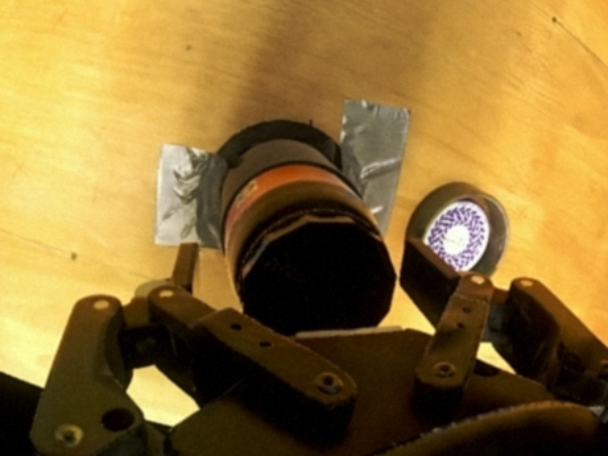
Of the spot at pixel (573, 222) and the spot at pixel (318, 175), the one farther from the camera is the spot at pixel (573, 222).
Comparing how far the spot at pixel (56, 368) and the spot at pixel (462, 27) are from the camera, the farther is the spot at pixel (462, 27).
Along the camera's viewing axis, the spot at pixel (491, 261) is 30.2 cm out.
